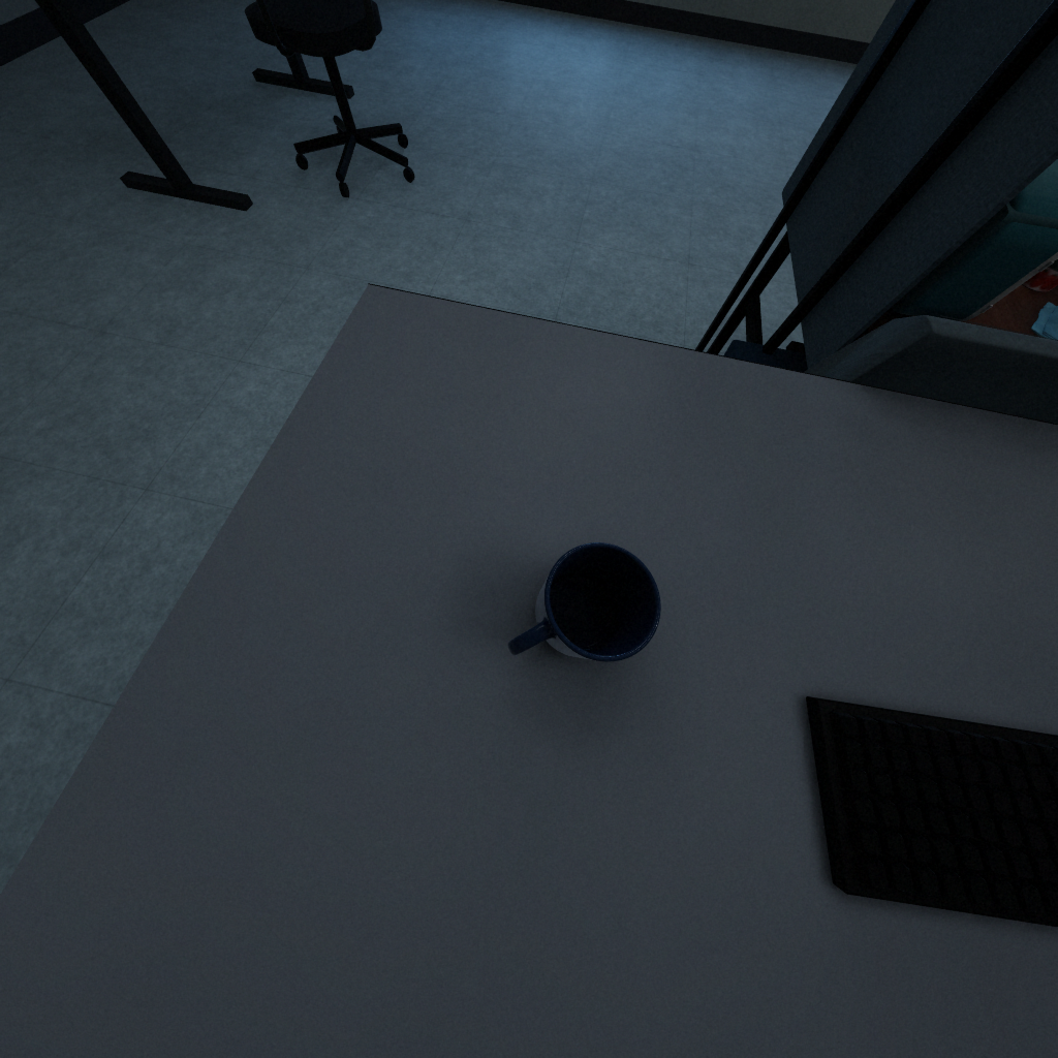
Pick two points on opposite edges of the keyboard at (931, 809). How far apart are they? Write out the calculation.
Real size ≈ 14.2 cm
Opposite edges: (917, 904), (946, 718)
Apparent size = sqrt((946 - 917)^2 + (904 - 718)^2) = 188 px
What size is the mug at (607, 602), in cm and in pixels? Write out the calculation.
Real size ≈ 8.8 cm
Opposite edges: (537, 597), (661, 606)
Apparent size = sqrt((661 - 537)^2 + (606 - 597)^2) = 124 px
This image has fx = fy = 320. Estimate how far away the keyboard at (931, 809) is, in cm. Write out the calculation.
Depth = focal length * real size / apparent size = 320 * 14.2 / 188 = 24.2 cm
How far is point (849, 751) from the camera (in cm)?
25.7
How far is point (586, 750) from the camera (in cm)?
26.5
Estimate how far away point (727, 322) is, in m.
1.081
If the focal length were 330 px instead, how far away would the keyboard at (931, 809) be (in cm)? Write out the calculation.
Depth = focal length * real size / apparent size = 330 * 14.2 / 188 = 24.9 cm
